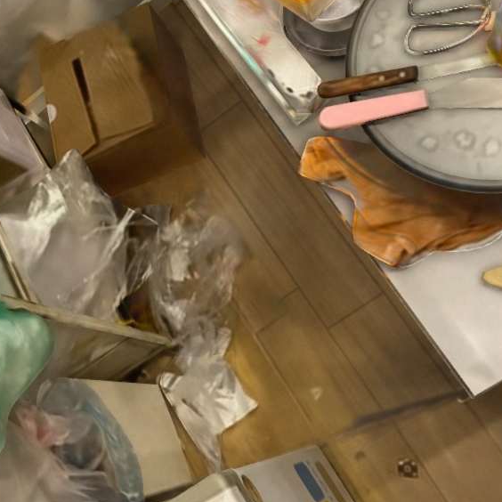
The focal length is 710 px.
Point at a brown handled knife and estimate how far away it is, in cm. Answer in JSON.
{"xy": [427, 71], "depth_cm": 75.7}
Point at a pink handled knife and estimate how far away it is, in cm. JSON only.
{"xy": [418, 101], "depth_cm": 74.6}
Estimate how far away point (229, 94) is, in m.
1.859
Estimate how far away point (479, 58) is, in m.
0.740
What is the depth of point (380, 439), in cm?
157.2
